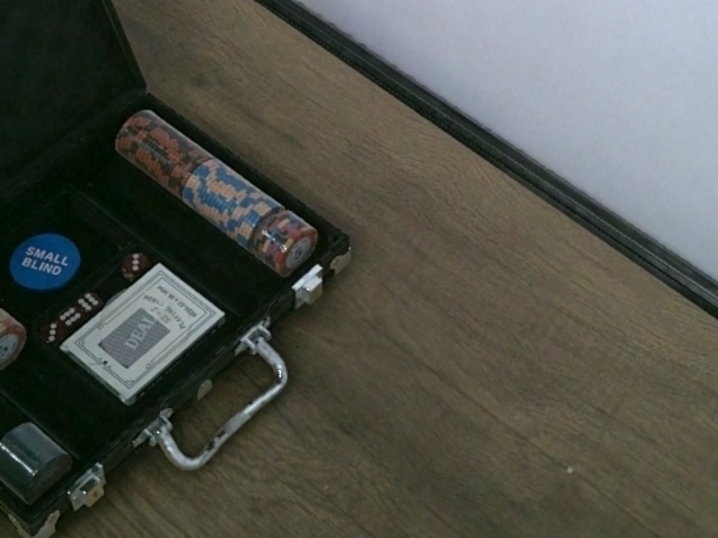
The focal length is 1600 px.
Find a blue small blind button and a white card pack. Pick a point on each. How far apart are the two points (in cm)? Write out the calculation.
Blue small blind button: pixel (34, 264), depth ≈ 113.2 cm
White card pack: pixel (118, 383), depth ≈ 105.2 cm
Difference across the image ≈ 10.4 cm
Depth difference = 113.2 - 105.2 = 8.0 cm
Distance = sqrt(difference across the image^2 + depth difference^2) = sqrt(10.4^2 + 8.0^2) = 13.1 cm
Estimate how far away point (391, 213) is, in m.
1.187
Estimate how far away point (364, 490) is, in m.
1.041
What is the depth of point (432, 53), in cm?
126.4
